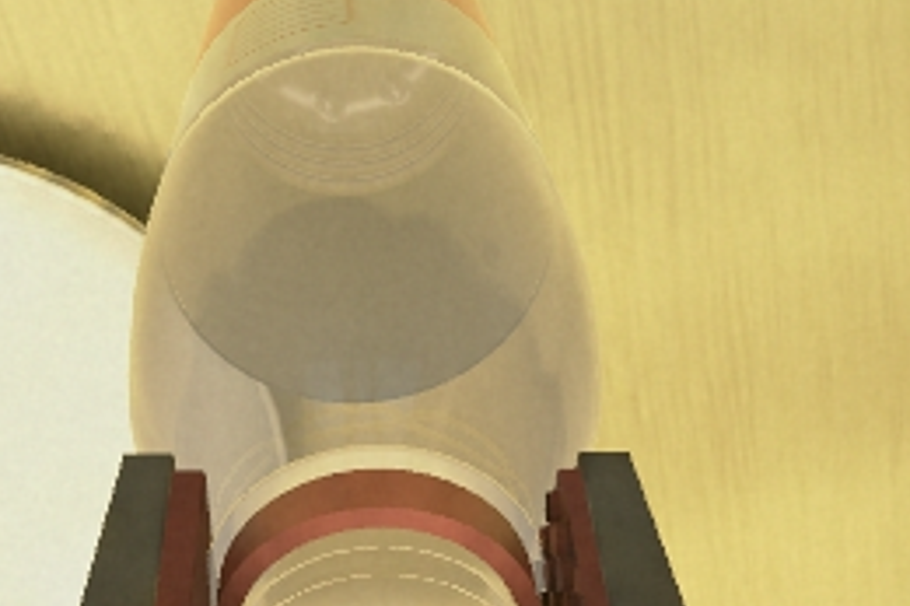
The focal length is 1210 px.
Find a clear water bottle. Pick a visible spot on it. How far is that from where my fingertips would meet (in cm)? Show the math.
Where the fingertips would meet: pixel (375, 554), depth ≈ 11.9 cm
Clear water bottle: pixel (355, 415), depth ≈ 11.5 cm
Forward = object depth - fingertip depth = 11.5 - 11.9 = -0.4 cm
Right of the fingertips ≈ -0.2 cm
Down from the fingertips ≈ -1.4 cm
Distance = √(forward² + right² + down²) = √((-0.4)² + (-0.2)² + (-1.4)²) = 1.5 cm
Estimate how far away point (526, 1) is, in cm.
32.3
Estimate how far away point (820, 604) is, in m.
0.424
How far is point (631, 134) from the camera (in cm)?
34.1
